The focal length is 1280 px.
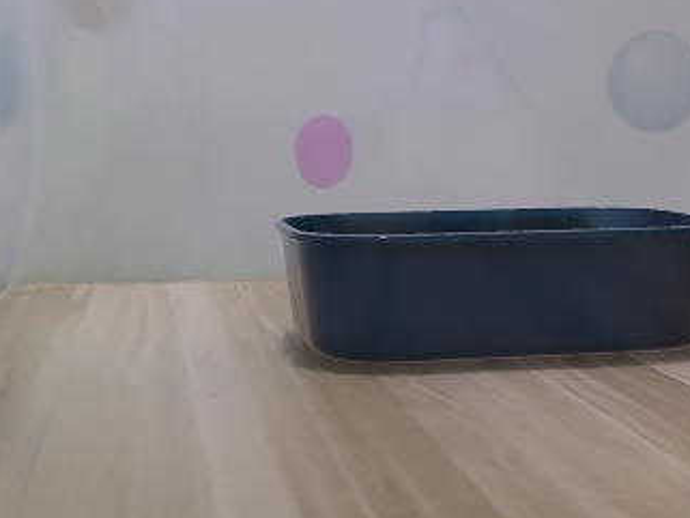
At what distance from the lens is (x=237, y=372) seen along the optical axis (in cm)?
64.2

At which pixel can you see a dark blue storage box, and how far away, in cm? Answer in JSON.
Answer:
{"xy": [471, 289], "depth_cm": 64.4}

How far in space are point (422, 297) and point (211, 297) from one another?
30.6 cm

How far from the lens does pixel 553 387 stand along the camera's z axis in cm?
59.3

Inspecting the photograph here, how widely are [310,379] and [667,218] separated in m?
0.267

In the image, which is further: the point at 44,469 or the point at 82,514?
the point at 44,469

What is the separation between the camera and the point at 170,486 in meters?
0.443

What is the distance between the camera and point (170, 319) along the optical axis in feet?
2.691

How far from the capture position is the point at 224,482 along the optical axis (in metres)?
0.447

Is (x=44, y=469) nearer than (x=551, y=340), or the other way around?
(x=44, y=469)

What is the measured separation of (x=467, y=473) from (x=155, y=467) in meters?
0.113

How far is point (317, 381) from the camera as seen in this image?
617mm

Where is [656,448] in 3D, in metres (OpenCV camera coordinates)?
(0.118, 0.072, 0.483)

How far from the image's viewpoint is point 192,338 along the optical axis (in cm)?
74.6

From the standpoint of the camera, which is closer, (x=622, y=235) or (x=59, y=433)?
(x=59, y=433)

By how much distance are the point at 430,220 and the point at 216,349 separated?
0.549ft

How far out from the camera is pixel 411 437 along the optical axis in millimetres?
506

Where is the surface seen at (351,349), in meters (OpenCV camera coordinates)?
(0.003, 0.046, 0.650)
